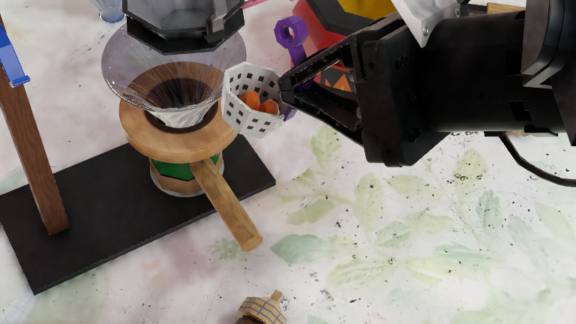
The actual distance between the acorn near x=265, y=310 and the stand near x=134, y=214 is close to 15.7 centimetres.
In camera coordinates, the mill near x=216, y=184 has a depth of 68.2 centimetres.
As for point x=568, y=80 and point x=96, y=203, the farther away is point x=96, y=203.
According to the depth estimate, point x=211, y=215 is 73.1 centimetres from the camera.
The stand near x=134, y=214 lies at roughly 72.0 centimetres from the camera.
